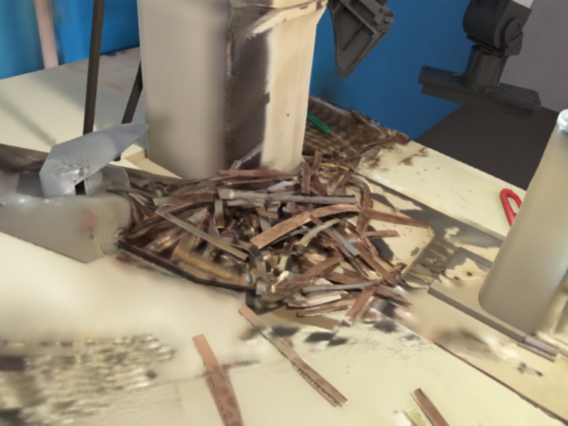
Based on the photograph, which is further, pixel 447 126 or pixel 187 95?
pixel 447 126

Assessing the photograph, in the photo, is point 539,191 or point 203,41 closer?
point 539,191

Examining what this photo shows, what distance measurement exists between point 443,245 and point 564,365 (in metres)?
0.16

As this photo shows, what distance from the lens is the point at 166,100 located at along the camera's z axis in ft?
1.69

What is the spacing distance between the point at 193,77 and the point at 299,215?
0.16 metres

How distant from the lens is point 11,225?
449 mm

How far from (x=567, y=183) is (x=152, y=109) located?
385 millimetres

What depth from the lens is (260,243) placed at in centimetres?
41.1

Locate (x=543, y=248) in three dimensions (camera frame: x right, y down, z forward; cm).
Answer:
(19.6, 2.7, 38.5)

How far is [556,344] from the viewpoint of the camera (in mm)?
416

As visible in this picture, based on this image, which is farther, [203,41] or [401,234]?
[401,234]

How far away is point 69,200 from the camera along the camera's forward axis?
1.507 feet

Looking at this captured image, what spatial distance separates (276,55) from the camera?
44.7 cm

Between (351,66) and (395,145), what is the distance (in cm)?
12.1

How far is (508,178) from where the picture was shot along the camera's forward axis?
2.17m

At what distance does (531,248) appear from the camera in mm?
390

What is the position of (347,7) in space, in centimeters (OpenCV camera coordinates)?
(8.0, -25.6, 64.5)

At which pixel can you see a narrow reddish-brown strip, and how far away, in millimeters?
(236, 418), 336 millimeters
